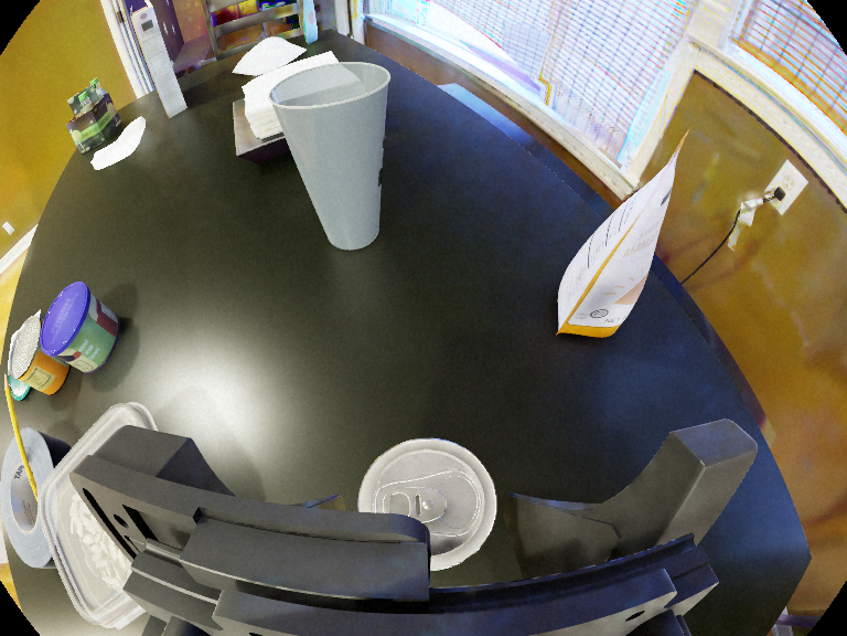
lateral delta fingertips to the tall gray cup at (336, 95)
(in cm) left 7.5 cm
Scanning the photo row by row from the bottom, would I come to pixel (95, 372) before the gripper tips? no
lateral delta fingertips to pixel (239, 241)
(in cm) left 21.1 cm
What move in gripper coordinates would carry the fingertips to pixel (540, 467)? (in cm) right 9.6 cm, then down 6.8 cm, then forward 8.6 cm
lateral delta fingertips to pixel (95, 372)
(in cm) left 37.9 cm
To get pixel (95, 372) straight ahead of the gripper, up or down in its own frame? down
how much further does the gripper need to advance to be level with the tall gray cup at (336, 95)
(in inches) about 8.2 in
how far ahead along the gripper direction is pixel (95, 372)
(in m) about 0.132 m
